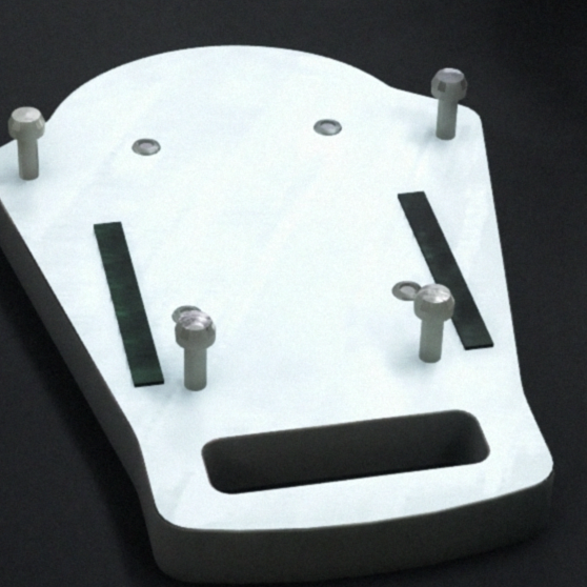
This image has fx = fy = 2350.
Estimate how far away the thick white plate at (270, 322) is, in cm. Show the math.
Actual span ≈ 15.6 cm
Edge pixels: (63, 358), (504, 265)
Span in pixels = √((504 - 63)² + (358 - 265)²) = 451 px
Distance from the camera = focal length · actual span / span in pixels = 2350 · 15.6 / 451 = 81.3 cm
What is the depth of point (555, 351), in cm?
81.4
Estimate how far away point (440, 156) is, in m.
0.871
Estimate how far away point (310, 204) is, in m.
0.845
